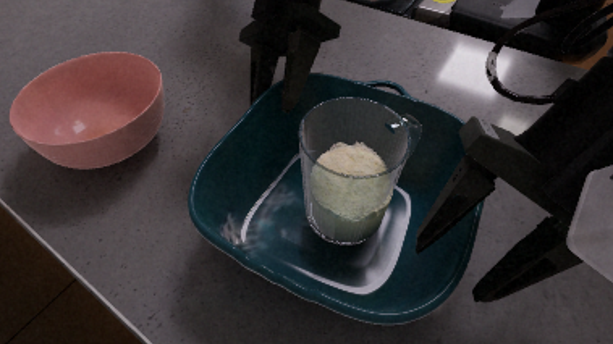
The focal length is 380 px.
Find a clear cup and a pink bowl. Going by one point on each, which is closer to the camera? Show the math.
Clear cup: at (333, 201), depth ≈ 28.2 cm
Pink bowl: at (125, 107), depth ≈ 46.4 cm
Depths: 28.2 < 46.4
Closer: clear cup
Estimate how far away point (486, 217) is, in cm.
35.6
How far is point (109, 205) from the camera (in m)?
0.376
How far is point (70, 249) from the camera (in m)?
0.344
